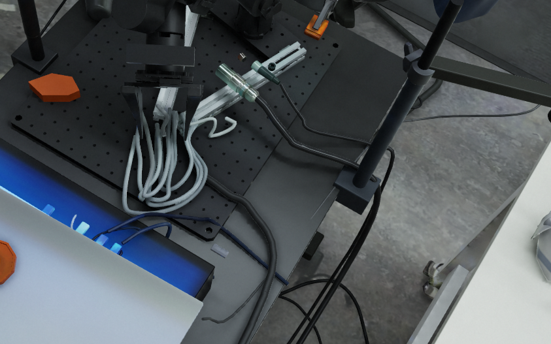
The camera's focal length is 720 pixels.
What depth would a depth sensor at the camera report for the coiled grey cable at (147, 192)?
110.0 centimetres

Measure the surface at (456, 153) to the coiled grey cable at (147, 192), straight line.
128.3 centimetres

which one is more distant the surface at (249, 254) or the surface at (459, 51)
The surface at (459, 51)

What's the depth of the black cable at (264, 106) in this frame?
114.1 centimetres

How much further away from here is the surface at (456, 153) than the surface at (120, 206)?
103.9 centimetres

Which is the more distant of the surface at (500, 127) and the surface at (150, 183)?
The surface at (500, 127)

